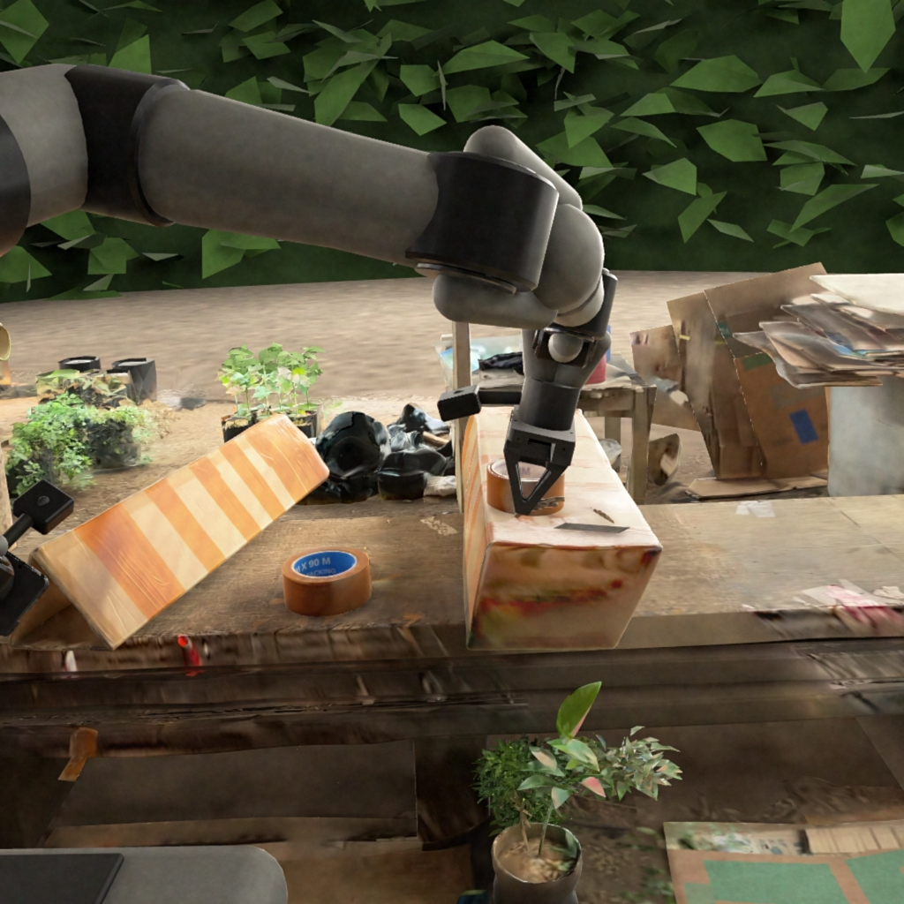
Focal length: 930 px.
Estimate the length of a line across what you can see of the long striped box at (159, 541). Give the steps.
Physical size: about 14.0 cm
Edge pixels: (133, 494), (187, 591)
Size in the image = sqrt((187 - 133)^2 + (591 - 494)^2) = 111 px
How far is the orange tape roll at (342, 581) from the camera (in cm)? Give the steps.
Physical size: about 10.5 cm
Edge pixels: (283, 585), (371, 577)
Size in the image = sqrt((371 - 283)^2 + (585 - 577)^2) = 88 px
Depth = focal length * physical size / size in the image = 930 * 10.5 / 88 = 111.0 cm
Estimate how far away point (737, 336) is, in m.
2.06
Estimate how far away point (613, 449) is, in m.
2.30
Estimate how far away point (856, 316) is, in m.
1.96
